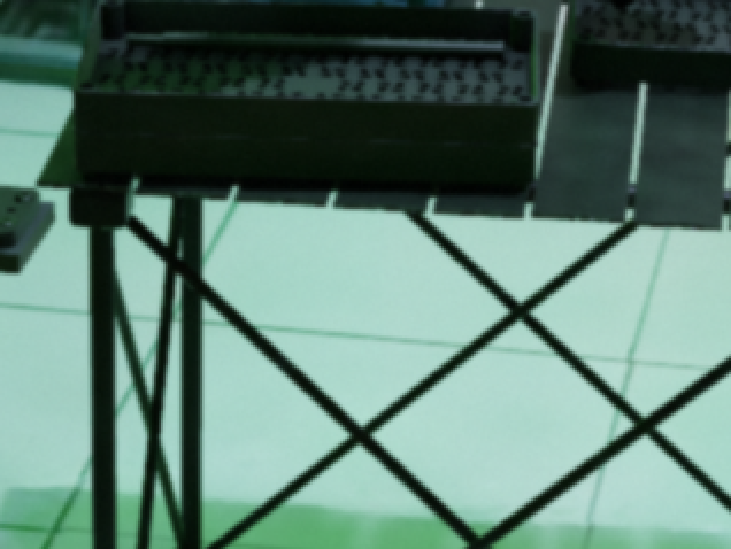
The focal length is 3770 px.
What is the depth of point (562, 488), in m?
2.38
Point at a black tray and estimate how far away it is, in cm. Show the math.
Pixel: (458, 118)
Opposite edges: (78, 63), (540, 77)
Apparent span = √((540 − 78)² + (77 − 63)²) = 462 px
Physical span ≈ 28.8 cm
Distance = focal length × physical span / apparent span = 3770 × 28.8 / 462 = 235.0 cm
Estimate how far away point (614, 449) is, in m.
2.37
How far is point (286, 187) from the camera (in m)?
2.27
